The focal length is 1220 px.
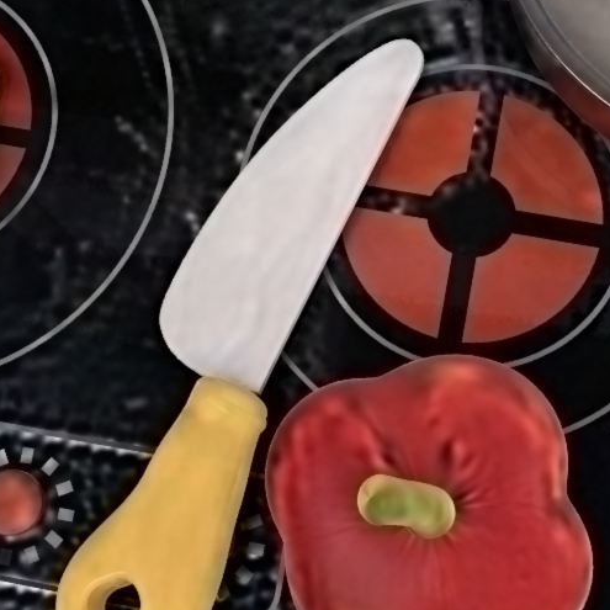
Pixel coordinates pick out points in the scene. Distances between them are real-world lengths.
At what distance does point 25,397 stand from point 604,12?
0.135m

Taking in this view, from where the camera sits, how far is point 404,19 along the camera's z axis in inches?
9.58

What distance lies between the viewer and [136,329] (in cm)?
23.4

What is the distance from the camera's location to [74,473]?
0.229 m

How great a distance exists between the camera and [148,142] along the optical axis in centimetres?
24.2

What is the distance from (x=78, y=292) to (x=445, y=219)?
0.072 m

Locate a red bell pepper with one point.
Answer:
(434, 566)

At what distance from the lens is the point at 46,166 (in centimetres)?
24.2

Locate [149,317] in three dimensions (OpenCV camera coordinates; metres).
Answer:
(-0.030, 0.002, 0.235)

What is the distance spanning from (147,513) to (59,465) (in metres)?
0.025

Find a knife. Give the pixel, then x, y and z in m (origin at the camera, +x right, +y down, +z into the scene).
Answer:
[308, 206], at (0.001, -0.019, 0.232)

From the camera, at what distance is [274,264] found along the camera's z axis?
23.0 centimetres

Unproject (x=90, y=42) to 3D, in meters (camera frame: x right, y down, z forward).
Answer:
(-0.043, -0.052, 0.247)

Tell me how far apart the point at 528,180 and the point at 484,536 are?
0.088m

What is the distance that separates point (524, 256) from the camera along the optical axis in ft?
0.762

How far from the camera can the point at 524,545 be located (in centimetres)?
17.0
